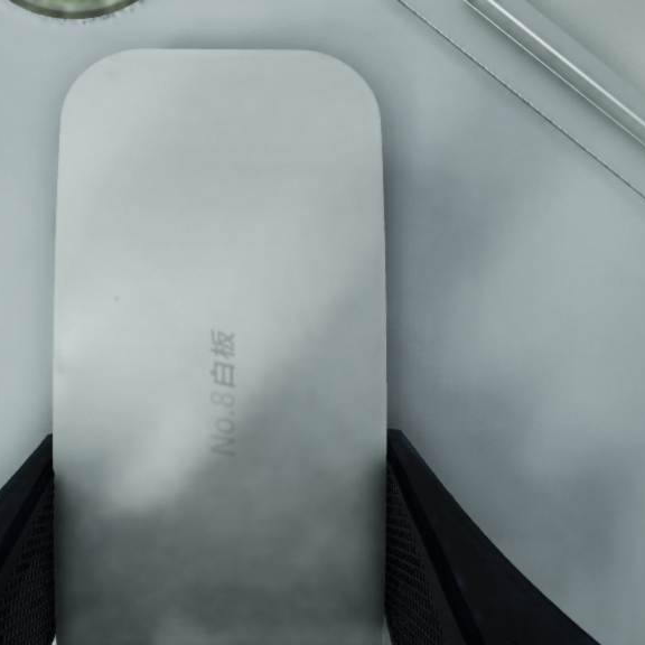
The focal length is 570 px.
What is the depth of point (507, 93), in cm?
13.3
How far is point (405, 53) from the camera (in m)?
0.133
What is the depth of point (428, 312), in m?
0.132
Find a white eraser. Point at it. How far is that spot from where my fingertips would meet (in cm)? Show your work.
Where the fingertips would meet: at (225, 464), depth ≈ 11.8 cm
White eraser: at (259, 299), depth ≈ 10.0 cm
Forward = object depth − fingertip depth = 10.0 − 11.8 = -1.8 cm
Right of the fingertips ≈ 0.7 cm
Down from the fingertips ≈ -3.3 cm
Total distance = √(forward² + right² + down²) = √((-1.8)² + 0.7² + (-3.3)²) = 3.8 cm
